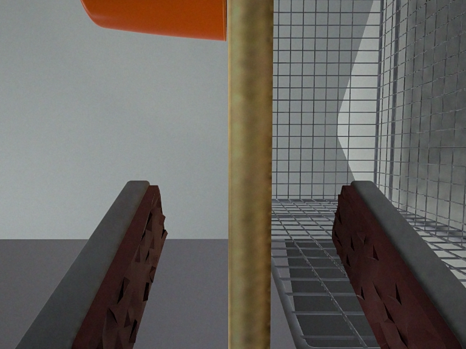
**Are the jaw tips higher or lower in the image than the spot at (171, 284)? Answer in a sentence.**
In the image, the jaw tips appear higher than the spot at (171, 284).

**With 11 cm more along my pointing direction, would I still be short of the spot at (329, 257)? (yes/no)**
no

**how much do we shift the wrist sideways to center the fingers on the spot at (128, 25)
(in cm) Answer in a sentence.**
It comes to 6.9 cm left.

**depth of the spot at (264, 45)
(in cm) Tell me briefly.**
Estimated at 6.1 cm.

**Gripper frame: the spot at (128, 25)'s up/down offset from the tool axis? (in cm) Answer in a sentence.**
I'd say 3.6 cm up.

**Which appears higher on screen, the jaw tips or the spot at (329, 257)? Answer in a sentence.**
The jaw tips are higher in the image.

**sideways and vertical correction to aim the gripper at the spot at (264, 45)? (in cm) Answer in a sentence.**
Slide 0.2 cm right and 3.8 cm up.

